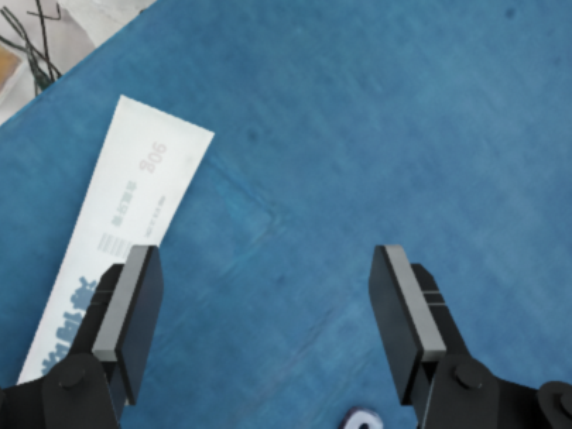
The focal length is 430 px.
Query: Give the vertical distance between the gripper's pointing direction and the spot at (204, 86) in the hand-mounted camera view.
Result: 1.0 cm up
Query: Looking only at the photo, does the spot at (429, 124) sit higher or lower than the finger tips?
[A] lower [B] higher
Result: [B]
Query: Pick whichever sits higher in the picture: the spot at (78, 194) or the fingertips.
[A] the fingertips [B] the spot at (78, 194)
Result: [B]
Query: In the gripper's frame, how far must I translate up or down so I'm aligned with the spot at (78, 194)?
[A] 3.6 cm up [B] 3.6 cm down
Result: [B]
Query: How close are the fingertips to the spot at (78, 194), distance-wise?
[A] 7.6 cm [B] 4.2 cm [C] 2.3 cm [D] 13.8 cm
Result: [D]
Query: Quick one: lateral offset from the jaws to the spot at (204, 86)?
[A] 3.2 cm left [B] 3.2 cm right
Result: [A]
